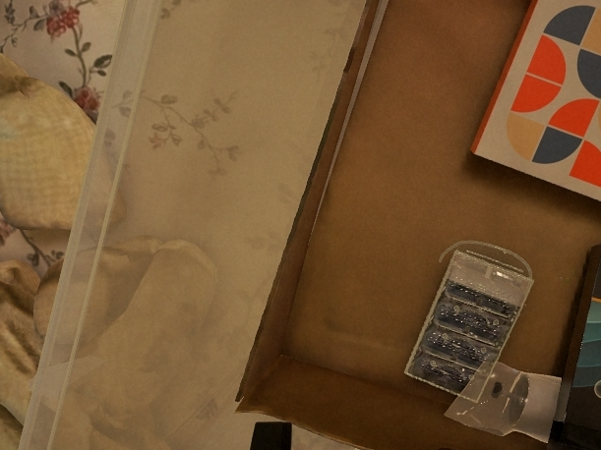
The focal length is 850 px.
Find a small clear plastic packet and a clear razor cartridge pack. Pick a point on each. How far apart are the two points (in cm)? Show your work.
Small clear plastic packet: at (507, 406), depth ≈ 45.2 cm
Clear razor cartridge pack: at (467, 337), depth ≈ 46.6 cm
Gap across the image ≈ 4.0 cm
Depth gap = 46.6 - 45.2 = 1.4 cm
Total distance = sqrt(gap across the image^2 + depth gap^2) = sqrt(4.0^2 + 1.4^2) = 4.2 cm
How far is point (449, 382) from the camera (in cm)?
48.3
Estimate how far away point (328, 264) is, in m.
0.50
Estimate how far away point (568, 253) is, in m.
0.47
